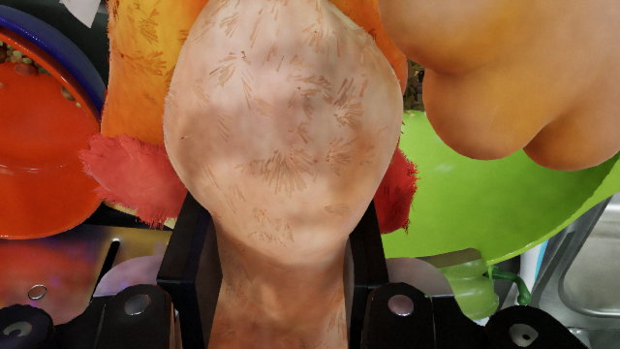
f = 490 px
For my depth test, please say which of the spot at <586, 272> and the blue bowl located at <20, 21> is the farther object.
The spot at <586, 272>.
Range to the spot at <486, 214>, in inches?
10.8 in.
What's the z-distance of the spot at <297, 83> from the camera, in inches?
3.4 in.
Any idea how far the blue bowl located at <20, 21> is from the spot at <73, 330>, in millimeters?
202 mm.
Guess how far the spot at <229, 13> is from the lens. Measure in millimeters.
90 mm.
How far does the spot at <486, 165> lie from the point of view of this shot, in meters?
0.284 m.
